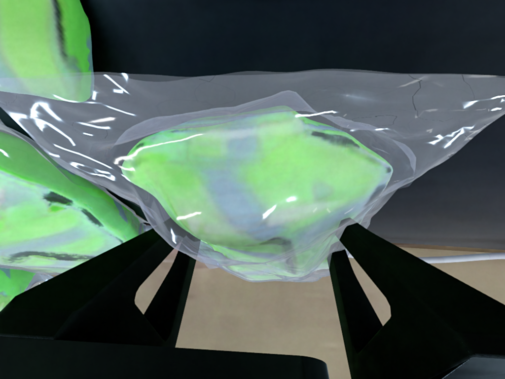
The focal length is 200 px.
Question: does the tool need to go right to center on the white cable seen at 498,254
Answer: Yes.

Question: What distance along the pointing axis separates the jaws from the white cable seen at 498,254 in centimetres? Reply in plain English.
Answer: About 4.6 centimeters, forward only.

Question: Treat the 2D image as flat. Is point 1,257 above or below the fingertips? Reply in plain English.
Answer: Point 1,257 appears below the fingertips in the 2D image.

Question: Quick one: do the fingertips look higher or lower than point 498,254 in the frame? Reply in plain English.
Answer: In the frame, the fingertips appear higher than point 498,254.

